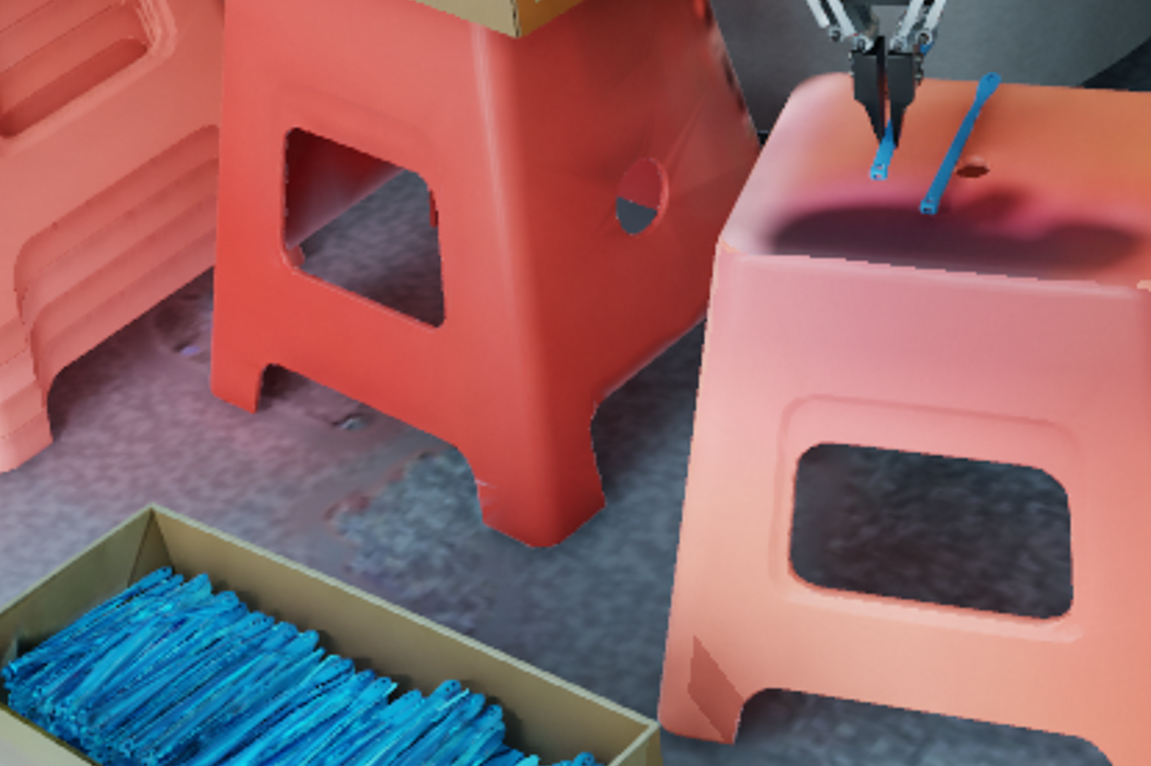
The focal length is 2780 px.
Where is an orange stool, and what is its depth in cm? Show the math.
Pixel: (1105, 209)
Edge pixels: (960, 715), (1039, 86)
Size in the image = sqrt((1039 - 960)^2 + (715 - 86)^2) = 634 px
Actual size ≈ 34.1 cm
Depth = focal length * actual size / size in the image = 2780 * 34.1 / 634 = 149.5 cm
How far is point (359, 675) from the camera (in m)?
1.51
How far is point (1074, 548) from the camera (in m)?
1.44
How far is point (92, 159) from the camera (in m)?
1.89
